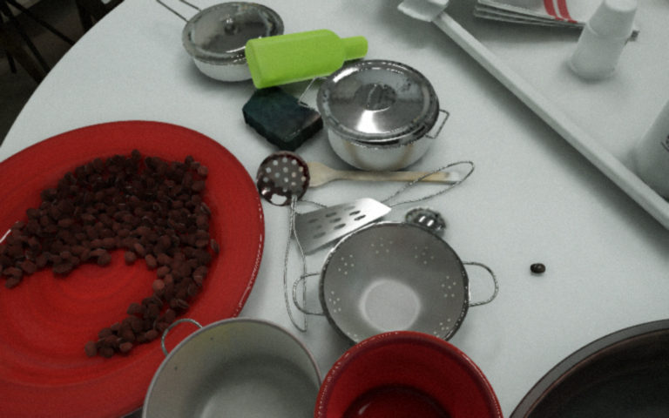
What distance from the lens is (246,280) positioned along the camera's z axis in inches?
13.79

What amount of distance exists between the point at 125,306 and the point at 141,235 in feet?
0.186

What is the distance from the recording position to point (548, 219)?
396 millimetres

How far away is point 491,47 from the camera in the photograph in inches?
20.02

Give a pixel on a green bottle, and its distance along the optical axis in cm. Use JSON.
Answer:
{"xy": [303, 59], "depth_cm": 46.6}

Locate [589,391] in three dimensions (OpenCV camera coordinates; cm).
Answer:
(15.2, 10.9, 30.2)

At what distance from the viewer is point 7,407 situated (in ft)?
1.023

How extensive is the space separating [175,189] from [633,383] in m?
0.354

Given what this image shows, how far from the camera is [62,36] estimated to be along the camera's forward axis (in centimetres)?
156.7

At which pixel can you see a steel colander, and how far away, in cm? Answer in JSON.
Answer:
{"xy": [394, 254], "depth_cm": 36.4}

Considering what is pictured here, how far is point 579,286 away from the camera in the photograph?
0.363 m

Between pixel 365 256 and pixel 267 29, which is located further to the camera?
pixel 267 29

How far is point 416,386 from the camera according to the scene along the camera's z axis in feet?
1.053

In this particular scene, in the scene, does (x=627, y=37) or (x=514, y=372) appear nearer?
(x=514, y=372)

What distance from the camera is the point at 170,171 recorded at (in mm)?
415

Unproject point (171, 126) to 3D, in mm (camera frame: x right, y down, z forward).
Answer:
(-142, -71, 438)

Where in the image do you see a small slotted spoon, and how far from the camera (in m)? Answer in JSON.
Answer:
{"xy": [260, 183], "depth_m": 0.421}

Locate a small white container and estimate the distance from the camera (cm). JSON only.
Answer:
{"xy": [598, 33], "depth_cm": 44.3}

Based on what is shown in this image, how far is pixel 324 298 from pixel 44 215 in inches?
9.72

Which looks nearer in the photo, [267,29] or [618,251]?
[618,251]

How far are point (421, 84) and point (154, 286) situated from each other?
0.885 feet
